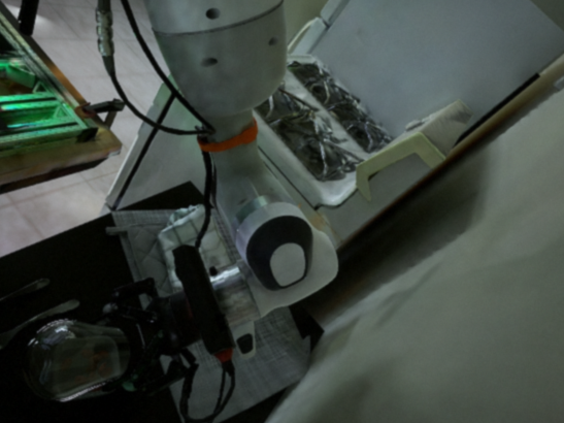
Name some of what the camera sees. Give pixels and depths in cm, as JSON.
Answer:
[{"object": "clear glass cup", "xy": [102, 351], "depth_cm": 44.4}, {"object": "silver fork", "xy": [0, 340], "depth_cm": 51.8}]

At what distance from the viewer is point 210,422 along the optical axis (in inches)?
18.01

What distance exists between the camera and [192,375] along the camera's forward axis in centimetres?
47.8

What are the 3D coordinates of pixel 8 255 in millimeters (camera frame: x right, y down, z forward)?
(-439, 71, 595)

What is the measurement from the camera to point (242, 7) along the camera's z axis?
27.1cm

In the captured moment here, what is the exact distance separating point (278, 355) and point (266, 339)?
4.0 cm

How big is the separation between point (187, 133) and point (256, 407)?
542 mm

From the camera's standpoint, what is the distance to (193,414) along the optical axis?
0.612 meters

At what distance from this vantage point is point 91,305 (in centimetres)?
62.3

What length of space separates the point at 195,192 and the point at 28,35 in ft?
1.859

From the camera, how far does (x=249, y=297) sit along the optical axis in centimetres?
48.7

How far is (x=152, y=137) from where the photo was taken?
3.783 ft

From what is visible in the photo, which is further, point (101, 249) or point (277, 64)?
point (101, 249)

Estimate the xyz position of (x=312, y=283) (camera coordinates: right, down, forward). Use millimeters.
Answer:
(42, 98, 516)

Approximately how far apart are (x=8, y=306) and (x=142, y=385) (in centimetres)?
26.1

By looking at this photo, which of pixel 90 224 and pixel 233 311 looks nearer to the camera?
pixel 233 311

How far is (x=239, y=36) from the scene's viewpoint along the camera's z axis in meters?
0.281

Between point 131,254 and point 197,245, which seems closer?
point 197,245
